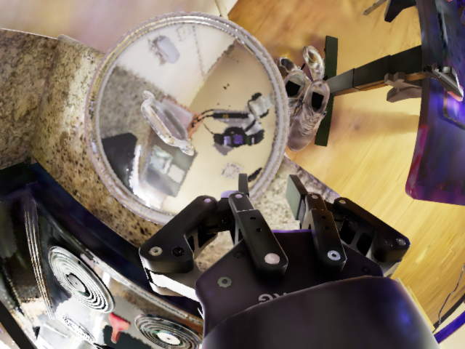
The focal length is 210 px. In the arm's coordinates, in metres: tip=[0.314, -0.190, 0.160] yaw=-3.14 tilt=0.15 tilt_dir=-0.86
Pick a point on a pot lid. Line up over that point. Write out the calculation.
Pot lid: at (153, 99)
Going straight down, the gripper lands at: (262, 158)
Error right in the image ≈ -0.144 m
Error up in the image ≈ 0.075 m
Image right, in the arm's axes = (cos(yaw), sin(yaw)) = (cos(-3.14), sin(-3.14)) = (-1.000, -0.002)
Image up, in the arm's axes = (-sin(yaw), cos(yaw)) = (0.002, -1.000)
Move = error right × image right + error up × image up = -0.144 × (-1.000, -0.002) + 0.075 × (0.002, -1.000) = (0.144, -0.075) m
Target = tip + move = (0.314, -0.190) + (0.144, -0.075) = (0.458, -0.265) m
Distance to move = √(0.144² + (-0.075)²) = 0.162 m
Lined up already (within 0.02 m)? 0.162 ≥ 0.02, so no
